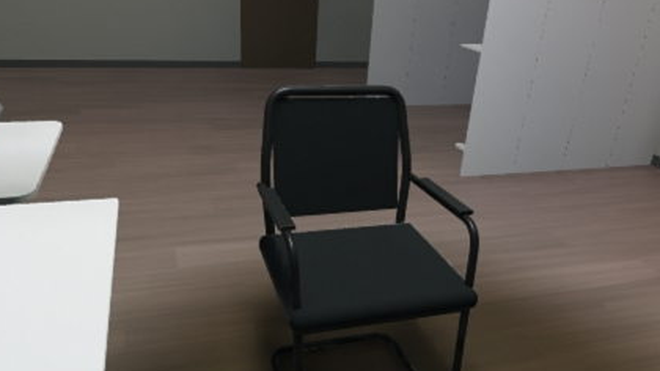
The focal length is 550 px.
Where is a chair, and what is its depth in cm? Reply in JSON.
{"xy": [333, 134], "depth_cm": 173.4}
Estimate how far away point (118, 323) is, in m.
2.036
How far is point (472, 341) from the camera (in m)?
2.062
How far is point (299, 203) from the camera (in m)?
1.747
